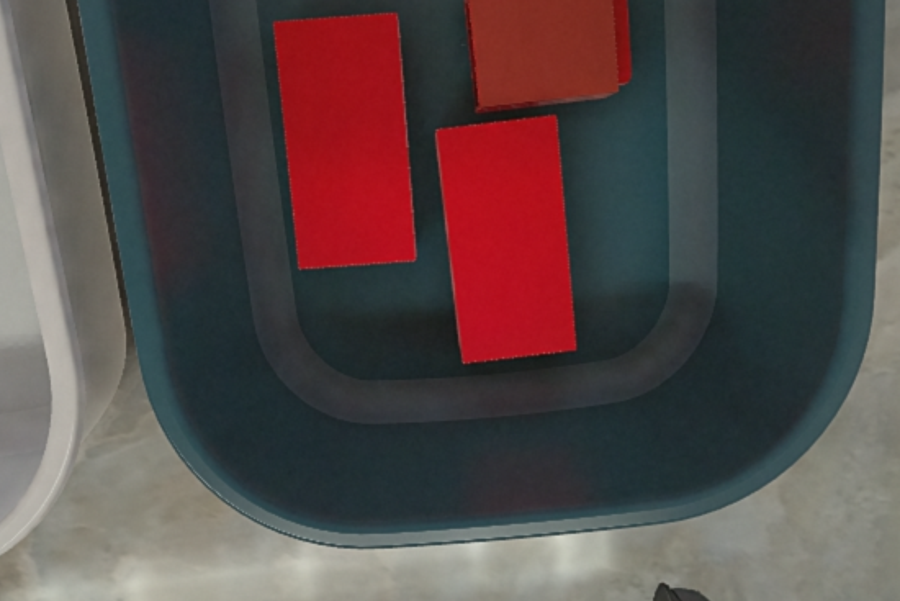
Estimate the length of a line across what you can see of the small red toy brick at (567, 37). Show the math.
Actual size ≈ 4.4 cm
Edge pixels: (469, 49), (628, 30)
Size in pixels = √((628 − 469)² + (49 − 30)²) = 160 px
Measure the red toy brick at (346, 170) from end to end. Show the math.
Actual size ≈ 6.4 cm
Edge pixels: (335, 18), (354, 265)
Size in pixels = √((354 − 335)² + (265 − 18)²) = 248 px
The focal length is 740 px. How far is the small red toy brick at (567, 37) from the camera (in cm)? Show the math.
Depth = focal length × actual size / size in pixels = 740 × 4.4 / 160 = 20.4 cm
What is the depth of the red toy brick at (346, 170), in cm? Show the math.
Depth = focal length × actual size / size in pixels = 740 × 6.4 / 248 = 19.1 cm
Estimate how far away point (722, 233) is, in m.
0.213
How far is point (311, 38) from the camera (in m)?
0.190
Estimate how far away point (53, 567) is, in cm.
24.4
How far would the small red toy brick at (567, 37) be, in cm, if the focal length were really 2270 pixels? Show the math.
Depth = focal length × actual size / size in pixels = 2270 × 4.4 / 160 = 62.4 cm
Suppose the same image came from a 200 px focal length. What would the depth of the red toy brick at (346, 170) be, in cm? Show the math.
Depth = focal length × actual size / size in pixels = 200 × 6.4 / 248 = 5.2 cm
